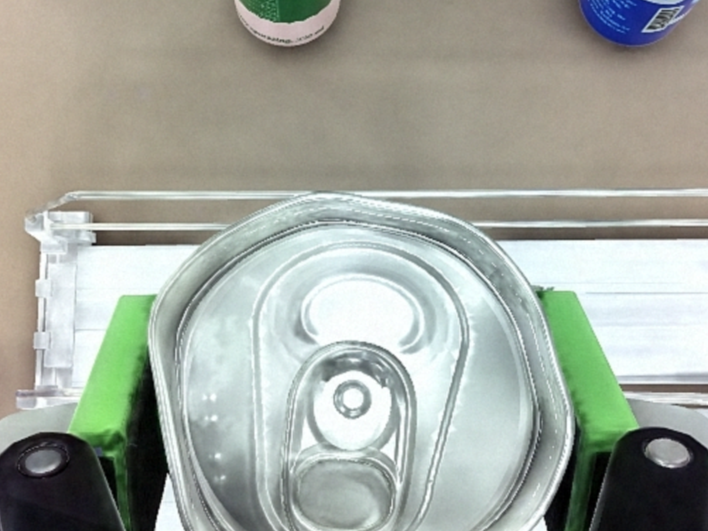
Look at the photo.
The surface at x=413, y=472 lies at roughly 11 cm from the camera.
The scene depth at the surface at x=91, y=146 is 45 cm.
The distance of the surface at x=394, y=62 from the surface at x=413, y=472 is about 37 cm.
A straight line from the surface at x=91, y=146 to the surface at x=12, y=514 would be 37 cm long.
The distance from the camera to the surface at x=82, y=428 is 11 cm.
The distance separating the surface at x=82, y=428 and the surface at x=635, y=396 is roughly 28 cm.
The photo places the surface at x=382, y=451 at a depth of 11 cm.
